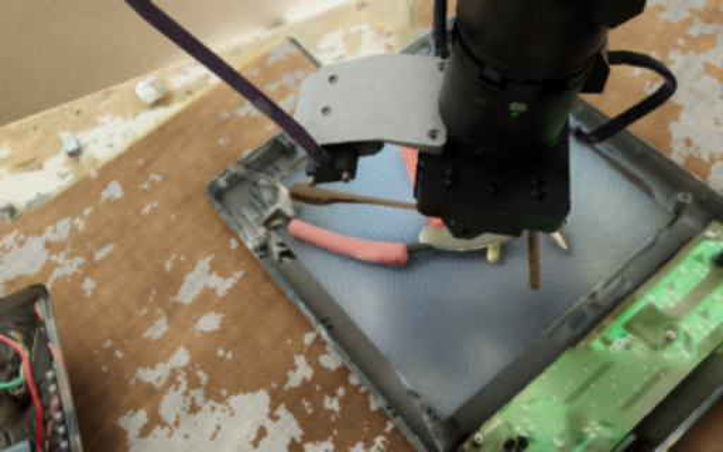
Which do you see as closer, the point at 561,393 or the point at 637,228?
the point at 561,393

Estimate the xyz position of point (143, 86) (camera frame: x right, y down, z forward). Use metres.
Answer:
(-0.197, -0.125, 0.603)

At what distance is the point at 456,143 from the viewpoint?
29.5 centimetres

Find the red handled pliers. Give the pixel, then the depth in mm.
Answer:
(437, 230), 481 mm

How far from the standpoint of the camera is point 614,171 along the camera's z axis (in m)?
0.505

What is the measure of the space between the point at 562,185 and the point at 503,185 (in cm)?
2.6

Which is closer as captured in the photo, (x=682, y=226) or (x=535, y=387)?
(x=535, y=387)

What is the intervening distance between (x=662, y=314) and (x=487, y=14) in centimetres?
27.8

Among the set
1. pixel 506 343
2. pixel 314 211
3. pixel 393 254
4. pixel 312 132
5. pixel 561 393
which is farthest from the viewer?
pixel 314 211

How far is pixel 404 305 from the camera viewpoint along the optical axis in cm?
47.0

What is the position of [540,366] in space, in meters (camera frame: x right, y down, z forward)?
(0.115, 0.091, 0.431)

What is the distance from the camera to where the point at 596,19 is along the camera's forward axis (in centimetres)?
21.8

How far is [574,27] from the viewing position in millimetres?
223

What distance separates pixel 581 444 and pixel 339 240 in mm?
211

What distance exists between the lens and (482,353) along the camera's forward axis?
17.49 inches

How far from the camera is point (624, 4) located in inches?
8.26

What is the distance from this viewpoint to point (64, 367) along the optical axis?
17.06 inches

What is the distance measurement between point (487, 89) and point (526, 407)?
0.228 meters
